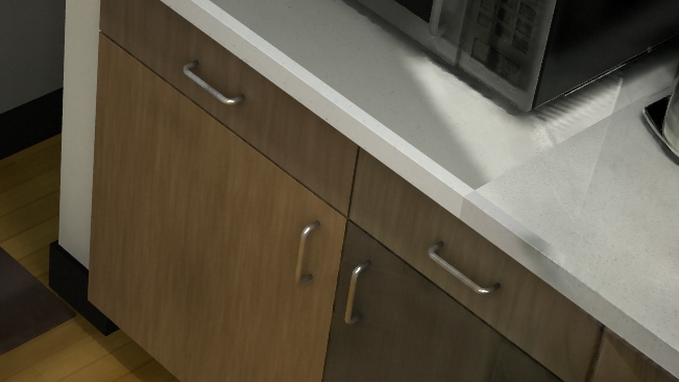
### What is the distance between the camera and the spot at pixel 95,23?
9.8 feet.

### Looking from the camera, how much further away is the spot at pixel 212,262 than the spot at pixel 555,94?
1.3 feet.

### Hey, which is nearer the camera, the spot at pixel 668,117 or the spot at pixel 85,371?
The spot at pixel 668,117.

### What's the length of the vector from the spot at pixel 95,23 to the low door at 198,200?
1.1 feet.

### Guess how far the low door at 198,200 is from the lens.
9.4 feet.

